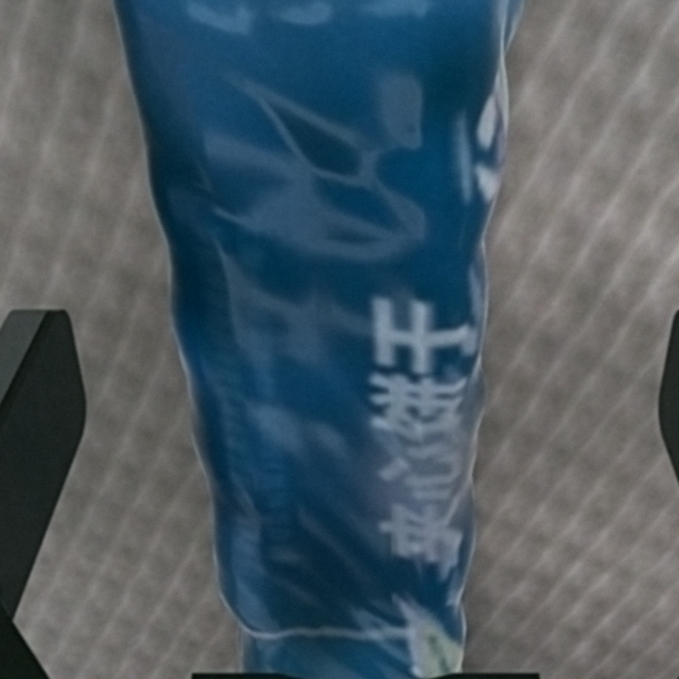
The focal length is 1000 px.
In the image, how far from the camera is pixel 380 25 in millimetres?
113

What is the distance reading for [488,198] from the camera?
130 millimetres

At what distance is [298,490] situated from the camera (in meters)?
0.16

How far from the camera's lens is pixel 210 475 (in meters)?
0.16

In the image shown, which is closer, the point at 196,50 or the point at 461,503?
the point at 196,50

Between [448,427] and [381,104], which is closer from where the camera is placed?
[381,104]

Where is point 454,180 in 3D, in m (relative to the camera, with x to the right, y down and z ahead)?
(0.015, -0.020, 0.126)

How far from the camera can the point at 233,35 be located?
115 millimetres

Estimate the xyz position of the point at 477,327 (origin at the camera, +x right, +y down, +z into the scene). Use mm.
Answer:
(20, -2, 141)

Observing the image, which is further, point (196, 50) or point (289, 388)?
point (289, 388)

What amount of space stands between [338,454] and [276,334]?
0.079ft

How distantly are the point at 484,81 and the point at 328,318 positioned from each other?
0.126 feet

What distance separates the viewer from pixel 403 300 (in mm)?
135

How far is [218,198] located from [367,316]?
0.03 metres

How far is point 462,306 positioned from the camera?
0.446ft

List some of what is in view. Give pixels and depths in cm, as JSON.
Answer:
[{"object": "long blue snack package", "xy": [328, 344], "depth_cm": 13.9}]

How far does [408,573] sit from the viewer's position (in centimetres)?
16.6
